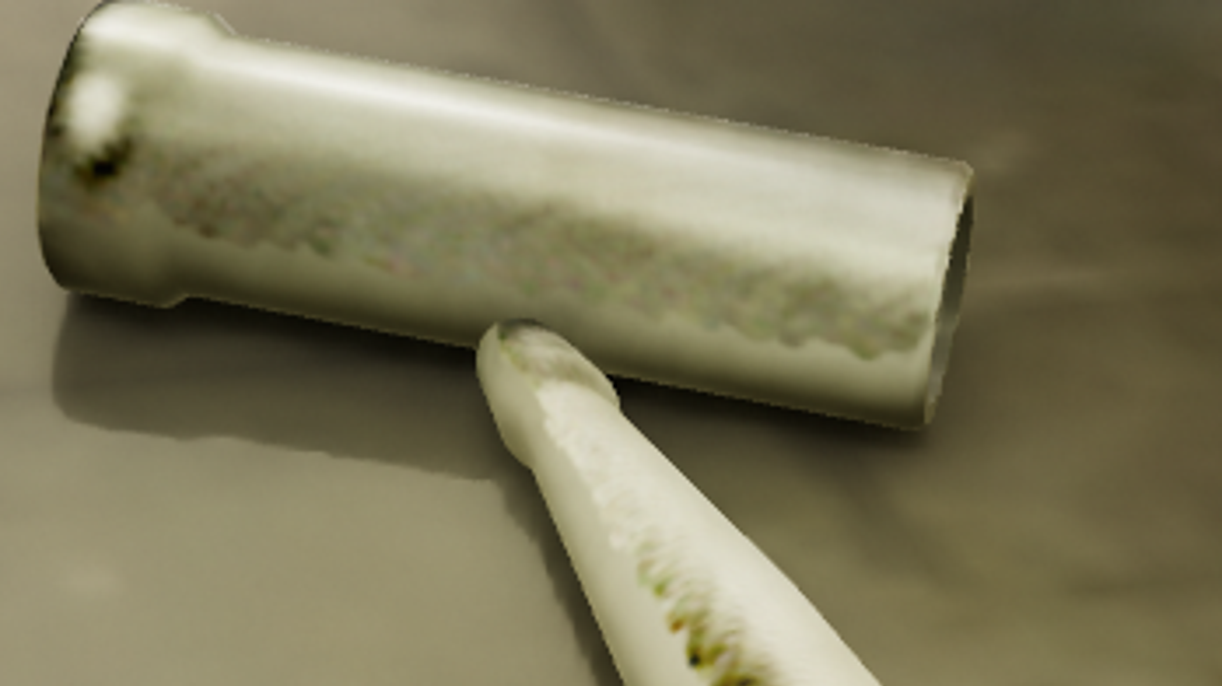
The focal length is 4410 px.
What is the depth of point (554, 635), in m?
0.35
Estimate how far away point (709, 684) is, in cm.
31.4
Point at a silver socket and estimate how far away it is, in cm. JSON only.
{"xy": [554, 187], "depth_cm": 36.7}
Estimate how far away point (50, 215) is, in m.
0.38
